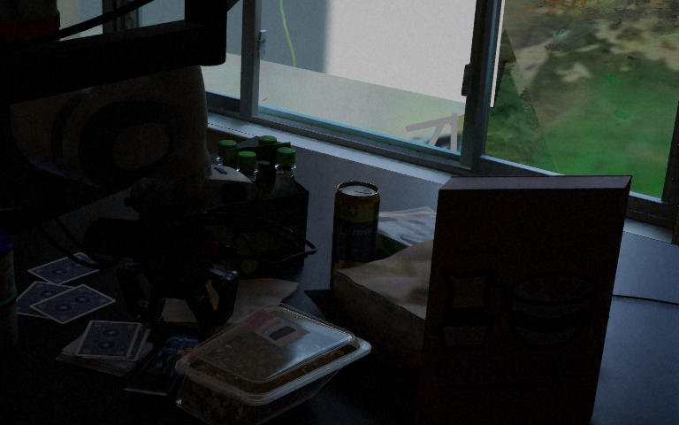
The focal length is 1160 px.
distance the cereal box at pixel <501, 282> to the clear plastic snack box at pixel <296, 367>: 0.227 m
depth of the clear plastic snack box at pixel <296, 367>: 1.192 m
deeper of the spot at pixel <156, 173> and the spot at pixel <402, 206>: the spot at pixel <402, 206>
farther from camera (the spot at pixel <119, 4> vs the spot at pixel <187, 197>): the spot at pixel <119, 4>
